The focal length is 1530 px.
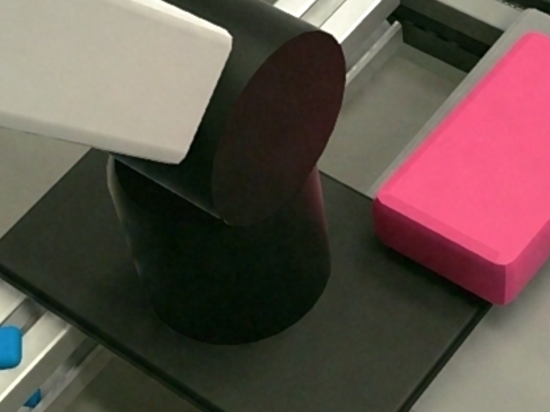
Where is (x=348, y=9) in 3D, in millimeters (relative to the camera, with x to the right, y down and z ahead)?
(23, -63, 493)

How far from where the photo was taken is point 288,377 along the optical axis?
1.328ft

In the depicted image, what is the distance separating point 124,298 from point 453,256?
0.093 meters

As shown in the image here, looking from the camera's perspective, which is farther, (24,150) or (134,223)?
(24,150)

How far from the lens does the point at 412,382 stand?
0.399 m

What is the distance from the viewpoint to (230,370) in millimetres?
408

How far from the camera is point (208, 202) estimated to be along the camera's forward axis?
34.7cm

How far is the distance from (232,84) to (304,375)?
10.1cm

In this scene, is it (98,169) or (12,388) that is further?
(98,169)

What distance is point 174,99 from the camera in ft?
1.064

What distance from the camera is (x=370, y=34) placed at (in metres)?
0.498

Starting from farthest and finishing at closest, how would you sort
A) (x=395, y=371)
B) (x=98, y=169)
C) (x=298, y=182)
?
(x=98, y=169), (x=395, y=371), (x=298, y=182)

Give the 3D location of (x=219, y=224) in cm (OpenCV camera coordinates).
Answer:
(-1.4, 0.4, 37.4)

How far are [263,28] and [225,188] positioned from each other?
3.7 cm

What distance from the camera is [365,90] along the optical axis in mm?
513

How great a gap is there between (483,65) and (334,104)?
0.356 feet

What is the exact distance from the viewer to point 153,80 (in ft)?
1.034
